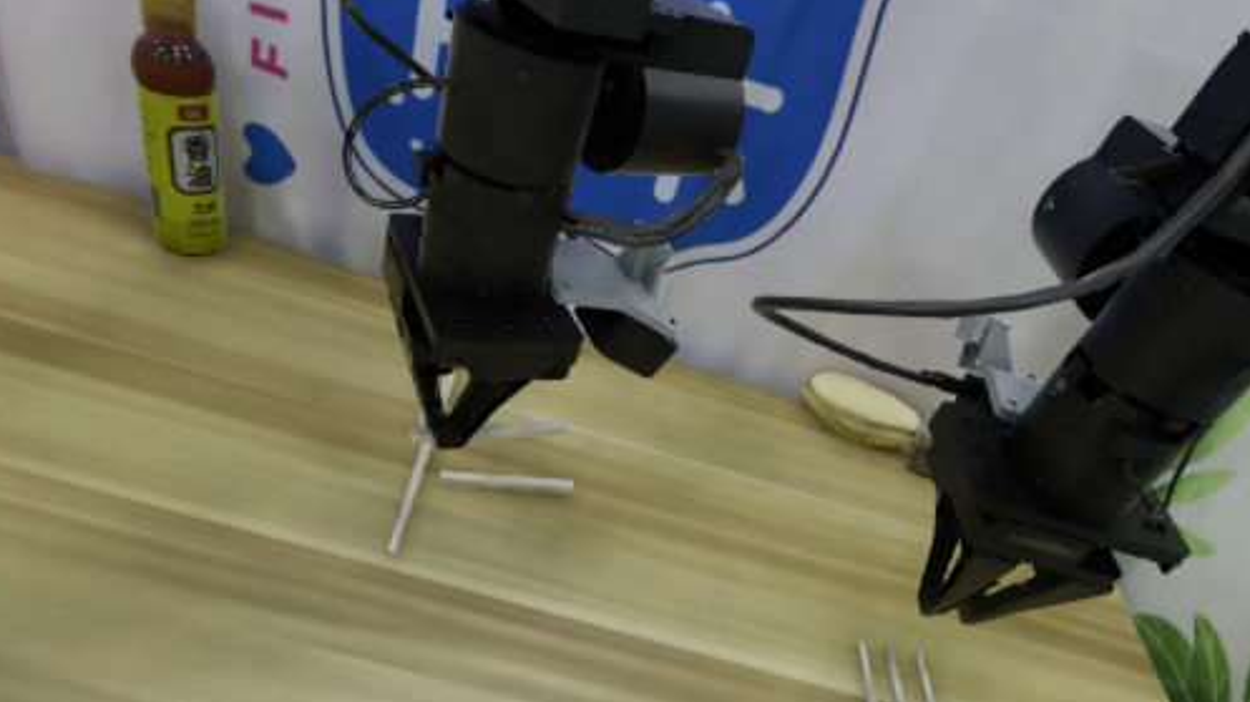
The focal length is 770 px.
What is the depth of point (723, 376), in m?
0.675
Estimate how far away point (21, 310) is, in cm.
49.5
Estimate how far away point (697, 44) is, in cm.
31.1
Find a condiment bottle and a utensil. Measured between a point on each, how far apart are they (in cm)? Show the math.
Condiment bottle: pixel (164, 111), depth: about 51.3 cm
Utensil: pixel (866, 413), depth: about 63.7 cm
Gap across the image: about 54.1 cm
Depth gap = 63.7 - 51.3 = 12.4 cm
Distance = sqrt(gap across the image^2 + depth gap^2) = sqrt(54.1^2 + 12.4^2) = 55.5 cm
